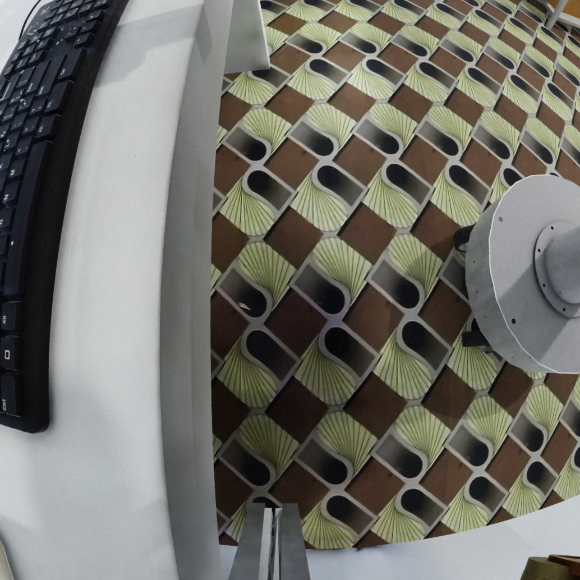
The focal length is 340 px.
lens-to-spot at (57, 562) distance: 14.9cm
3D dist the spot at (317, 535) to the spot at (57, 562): 101.9cm
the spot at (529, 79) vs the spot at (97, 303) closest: the spot at (97, 303)
